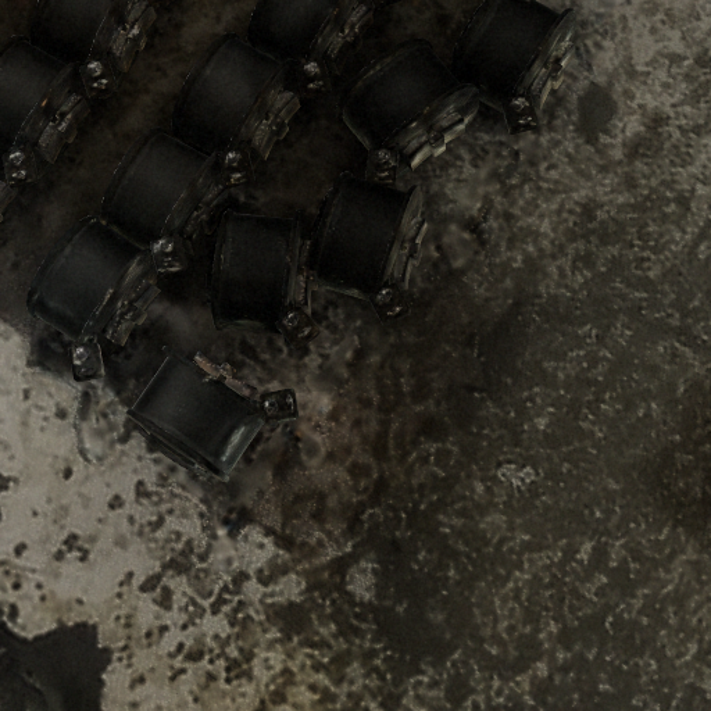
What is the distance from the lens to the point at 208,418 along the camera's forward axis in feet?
1.964

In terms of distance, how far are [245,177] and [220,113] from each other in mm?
19

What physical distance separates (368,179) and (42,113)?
0.086m

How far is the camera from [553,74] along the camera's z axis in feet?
2.043

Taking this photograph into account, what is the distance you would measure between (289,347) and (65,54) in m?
0.097

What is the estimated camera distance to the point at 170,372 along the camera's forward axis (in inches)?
23.72

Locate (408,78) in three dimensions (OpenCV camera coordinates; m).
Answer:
(0.014, -0.072, 0.617)

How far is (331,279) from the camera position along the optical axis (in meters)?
0.615

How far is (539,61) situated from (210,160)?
89 millimetres

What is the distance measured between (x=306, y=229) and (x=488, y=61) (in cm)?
6.4

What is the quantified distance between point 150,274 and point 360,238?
0.056 metres

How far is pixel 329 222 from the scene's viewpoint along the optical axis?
0.609 m

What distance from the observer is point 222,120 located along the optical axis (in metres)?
0.617

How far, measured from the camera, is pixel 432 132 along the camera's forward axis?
2.035ft

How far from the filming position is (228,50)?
621 mm

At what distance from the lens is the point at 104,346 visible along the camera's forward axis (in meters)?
0.620

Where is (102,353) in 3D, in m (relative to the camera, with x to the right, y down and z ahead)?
(-0.066, -0.001, 0.621)

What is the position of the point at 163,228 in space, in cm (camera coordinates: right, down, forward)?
(-4.9, -3.2, 60.6)
